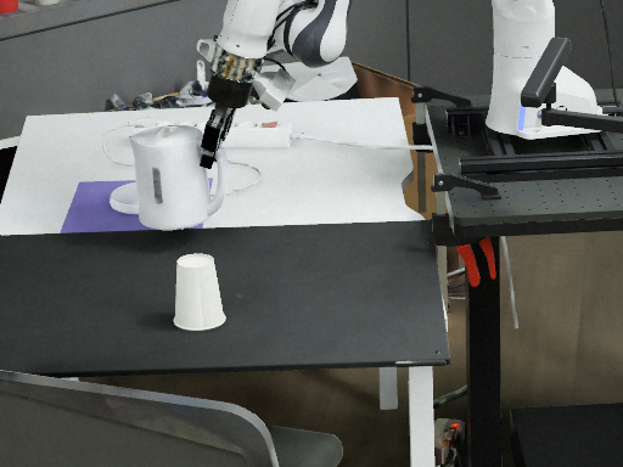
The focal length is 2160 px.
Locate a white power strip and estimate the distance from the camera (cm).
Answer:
(246, 139), 437.7 cm

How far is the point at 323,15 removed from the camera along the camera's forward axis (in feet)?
12.060

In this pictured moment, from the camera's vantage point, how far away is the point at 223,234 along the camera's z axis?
3.909 meters

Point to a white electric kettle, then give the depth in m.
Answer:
[169,196], 3.794 m

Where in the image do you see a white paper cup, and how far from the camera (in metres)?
[196,316], 3.505 metres

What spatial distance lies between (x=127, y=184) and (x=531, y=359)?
1.342 metres

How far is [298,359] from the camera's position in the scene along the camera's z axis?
3.389 metres

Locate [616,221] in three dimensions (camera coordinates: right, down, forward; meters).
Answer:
(0.523, -0.020, 3.698)

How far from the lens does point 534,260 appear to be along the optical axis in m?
5.654

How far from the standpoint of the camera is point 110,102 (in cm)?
542.9

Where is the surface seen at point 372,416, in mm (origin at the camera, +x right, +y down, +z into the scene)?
(138, 411, 4844)

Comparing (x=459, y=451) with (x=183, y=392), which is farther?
(x=183, y=392)

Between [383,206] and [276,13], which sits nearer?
[276,13]

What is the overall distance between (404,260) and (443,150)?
13.32 inches

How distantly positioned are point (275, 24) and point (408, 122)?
158.6cm

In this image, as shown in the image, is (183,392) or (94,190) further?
(183,392)

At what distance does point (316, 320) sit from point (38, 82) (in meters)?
1.954

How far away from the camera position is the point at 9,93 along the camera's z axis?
5.246 metres

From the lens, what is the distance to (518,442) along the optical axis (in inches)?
168.00

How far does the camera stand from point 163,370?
11.087 ft
